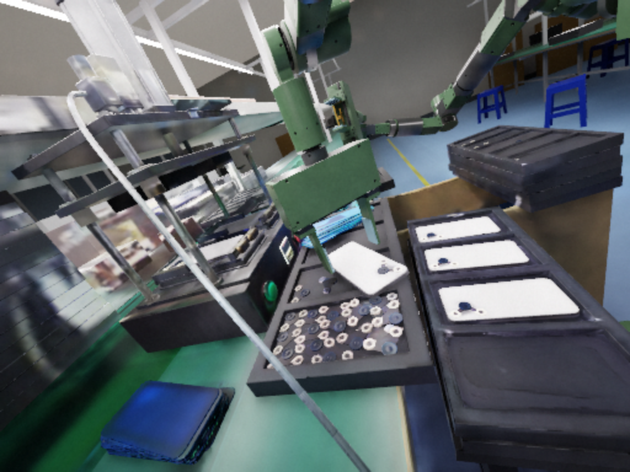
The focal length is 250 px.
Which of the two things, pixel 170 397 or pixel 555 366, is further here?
pixel 170 397

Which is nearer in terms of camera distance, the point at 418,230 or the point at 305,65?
the point at 305,65

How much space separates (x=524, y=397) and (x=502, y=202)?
105.9cm

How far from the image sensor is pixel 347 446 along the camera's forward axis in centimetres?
17.8

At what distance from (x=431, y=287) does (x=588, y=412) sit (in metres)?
0.229

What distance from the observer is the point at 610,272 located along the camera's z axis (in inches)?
43.56

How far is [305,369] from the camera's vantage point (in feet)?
0.941

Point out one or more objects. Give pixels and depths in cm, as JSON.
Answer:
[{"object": "white phone", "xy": [363, 269], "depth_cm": 39.9}, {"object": "dark grey parts tray", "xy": [417, 368], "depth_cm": 24.2}, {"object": "dark grey trays", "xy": [534, 139], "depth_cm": 77.1}, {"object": "long thin grey rod", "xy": [331, 428], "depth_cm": 18.2}]

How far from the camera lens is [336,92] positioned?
617mm

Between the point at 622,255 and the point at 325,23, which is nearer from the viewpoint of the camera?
the point at 325,23

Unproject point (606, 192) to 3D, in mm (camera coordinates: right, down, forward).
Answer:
(792, -119, 685)

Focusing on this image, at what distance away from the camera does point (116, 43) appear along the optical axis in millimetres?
381

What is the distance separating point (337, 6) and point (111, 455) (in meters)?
0.594

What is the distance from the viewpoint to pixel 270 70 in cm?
145.9

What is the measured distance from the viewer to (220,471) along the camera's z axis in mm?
253

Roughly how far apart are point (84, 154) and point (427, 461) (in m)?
1.157

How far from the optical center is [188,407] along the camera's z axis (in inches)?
11.89

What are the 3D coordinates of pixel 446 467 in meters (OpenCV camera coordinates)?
(0.399, 0.706, 0.766)
